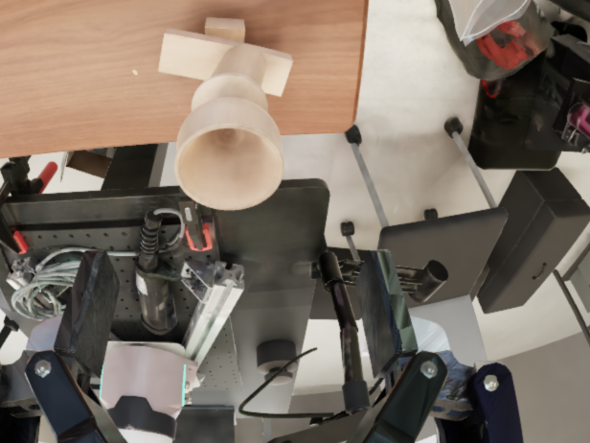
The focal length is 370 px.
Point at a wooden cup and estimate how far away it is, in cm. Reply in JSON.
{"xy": [233, 122], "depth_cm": 14.2}
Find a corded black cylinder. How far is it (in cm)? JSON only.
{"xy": [160, 317], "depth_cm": 51.4}
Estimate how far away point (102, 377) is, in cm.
55.4
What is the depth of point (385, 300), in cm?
9.9
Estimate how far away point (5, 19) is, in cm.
24.5
